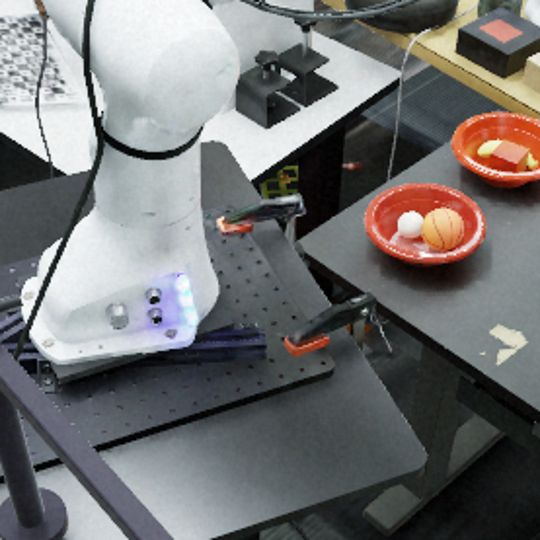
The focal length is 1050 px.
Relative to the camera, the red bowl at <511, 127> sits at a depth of 1.8 m.
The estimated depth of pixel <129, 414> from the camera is 1.1 m.
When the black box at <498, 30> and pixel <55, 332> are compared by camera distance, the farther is the black box at <498, 30>.
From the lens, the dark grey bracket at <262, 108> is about 1.9 m away.
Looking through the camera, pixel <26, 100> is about 2.0 m away.
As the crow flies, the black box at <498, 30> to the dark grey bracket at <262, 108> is 0.4 m.
